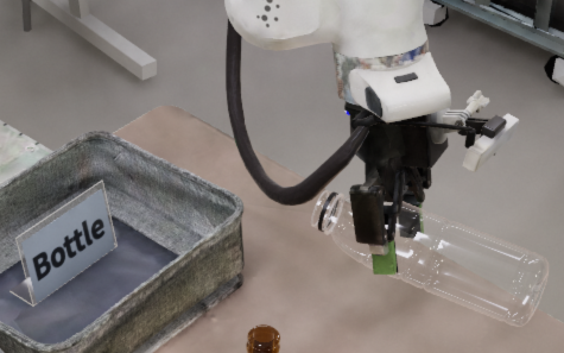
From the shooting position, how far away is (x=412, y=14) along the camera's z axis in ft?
4.516

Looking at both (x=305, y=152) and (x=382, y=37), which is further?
(x=305, y=152)

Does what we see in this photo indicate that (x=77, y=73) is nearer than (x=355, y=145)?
No

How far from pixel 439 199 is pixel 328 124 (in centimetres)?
32.4

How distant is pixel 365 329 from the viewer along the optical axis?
1517 millimetres

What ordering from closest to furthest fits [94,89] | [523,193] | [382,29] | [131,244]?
1. [382,29]
2. [131,244]
3. [523,193]
4. [94,89]

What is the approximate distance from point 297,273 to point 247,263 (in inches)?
2.09

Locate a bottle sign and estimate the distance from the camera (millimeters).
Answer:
[81, 235], 1541 millimeters

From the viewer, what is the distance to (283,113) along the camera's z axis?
3.282 meters

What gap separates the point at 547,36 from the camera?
3.355 m

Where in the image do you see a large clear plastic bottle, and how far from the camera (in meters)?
(505, 269), 1.439 meters

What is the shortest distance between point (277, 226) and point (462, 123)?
0.998 feet

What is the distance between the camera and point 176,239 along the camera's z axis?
159.0 cm

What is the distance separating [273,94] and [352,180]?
332 millimetres

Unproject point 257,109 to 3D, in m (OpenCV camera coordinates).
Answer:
(-0.053, -0.143, 3.287)

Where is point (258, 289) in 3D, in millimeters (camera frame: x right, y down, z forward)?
(-24, 114, 1555)

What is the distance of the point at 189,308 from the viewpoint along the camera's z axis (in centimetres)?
150.7

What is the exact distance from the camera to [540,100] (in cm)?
337.1

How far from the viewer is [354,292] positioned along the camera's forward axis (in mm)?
1559
